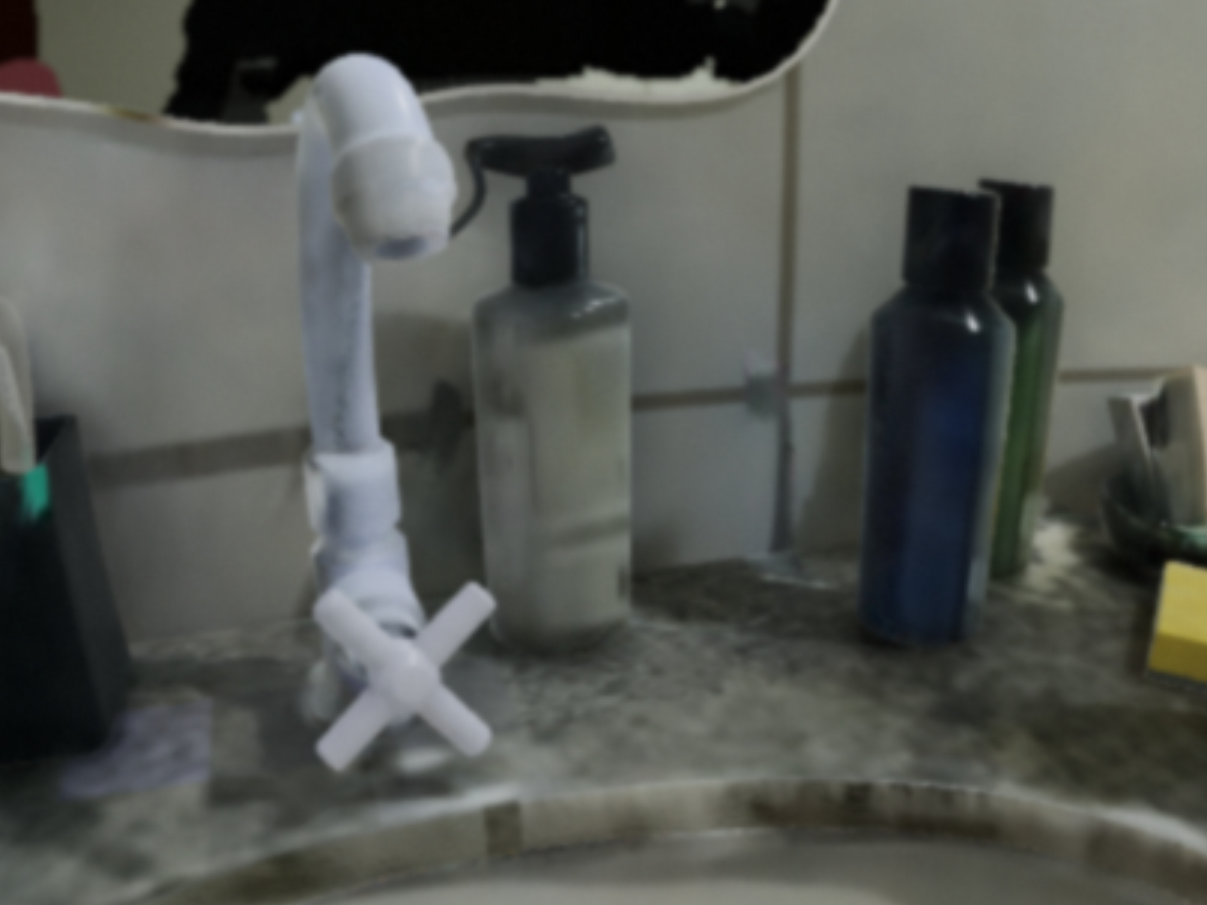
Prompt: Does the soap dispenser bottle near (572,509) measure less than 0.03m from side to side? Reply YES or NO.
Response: NO.

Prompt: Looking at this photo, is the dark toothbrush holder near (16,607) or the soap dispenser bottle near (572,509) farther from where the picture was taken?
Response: My answer is the soap dispenser bottle.

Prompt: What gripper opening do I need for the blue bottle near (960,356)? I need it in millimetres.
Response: I'd estimate 46mm.

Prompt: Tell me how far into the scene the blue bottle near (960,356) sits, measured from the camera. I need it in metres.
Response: That's 0.309m.

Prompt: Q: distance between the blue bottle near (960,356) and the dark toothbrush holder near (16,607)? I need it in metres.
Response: That's roughly 0.293m.

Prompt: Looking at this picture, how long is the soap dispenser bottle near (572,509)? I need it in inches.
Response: It comes to about 4.8in.

